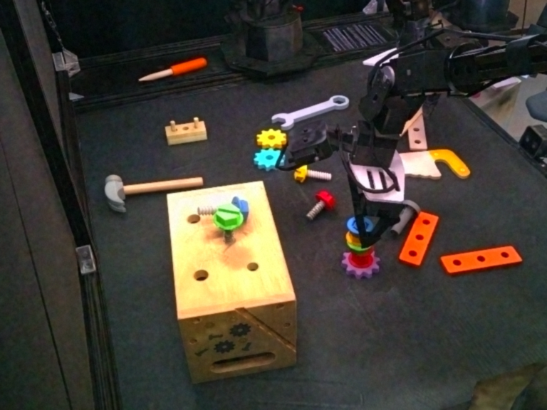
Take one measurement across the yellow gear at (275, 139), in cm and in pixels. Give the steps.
Actual size: about 5.2 cm
Edge pixels: (257, 139), (286, 139)
Size in pixels = 286 - 257 = 29 px
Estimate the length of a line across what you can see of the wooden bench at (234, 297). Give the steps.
Actual size: about 23.7 cm
Edge pixels: (214, 187), (248, 373)
Size in pixels = sqrt((248 - 214)^2 + (373 - 187)^2) = 189 px
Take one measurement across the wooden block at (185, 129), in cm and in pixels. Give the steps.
Actual size: about 7.1 cm
Edge pixels: (166, 133), (205, 127)
Size in pixels = sqrt((205 - 166)^2 + (133 - 127)^2) = 39 px
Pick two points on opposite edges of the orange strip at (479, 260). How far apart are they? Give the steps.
Actual size: about 11.2 cm
Edge pixels: (443, 266), (518, 254)
Size in pixels = sqrt((518 - 443)^2 + (266 - 254)^2) = 76 px
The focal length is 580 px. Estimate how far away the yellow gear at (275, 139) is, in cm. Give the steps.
Distance = focal length * actual size / size in pixels = 580 * 5.2 / 29 = 104.0 cm
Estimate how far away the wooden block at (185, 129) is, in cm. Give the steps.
Distance = focal length * actual size / size in pixels = 580 * 7.1 / 39 = 105.6 cm
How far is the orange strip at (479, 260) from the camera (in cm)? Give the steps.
Distance = focal length * actual size / size in pixels = 580 * 11.2 / 76 = 85.5 cm
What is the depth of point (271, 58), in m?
1.19
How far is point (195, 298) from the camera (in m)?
0.62
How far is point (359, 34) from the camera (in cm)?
137.1
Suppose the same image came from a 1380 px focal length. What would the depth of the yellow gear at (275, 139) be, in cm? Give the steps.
Distance = focal length * actual size / size in pixels = 1380 * 5.2 / 29 = 247.4 cm
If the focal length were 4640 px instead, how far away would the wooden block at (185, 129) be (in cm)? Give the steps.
Distance = focal length * actual size / size in pixels = 4640 * 7.1 / 39 = 844.7 cm
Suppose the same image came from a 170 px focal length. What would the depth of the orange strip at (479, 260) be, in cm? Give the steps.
Distance = focal length * actual size / size in pixels = 170 * 11.2 / 76 = 25.1 cm
